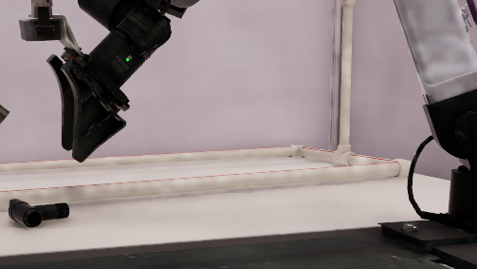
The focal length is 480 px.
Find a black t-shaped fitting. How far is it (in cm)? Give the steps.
Pixel: (22, 215)
Opposite edges: (8, 211), (68, 216)
Apparent size = sqrt((68 - 8)**2 + (216 - 211)**2) = 60 px
Real size ~ 7.3 cm
Distance = focal length * real size / apparent size = 480 * 7.3 / 60 = 58.4 cm
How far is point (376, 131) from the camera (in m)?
1.184
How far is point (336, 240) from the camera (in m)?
0.509
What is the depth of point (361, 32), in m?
1.222
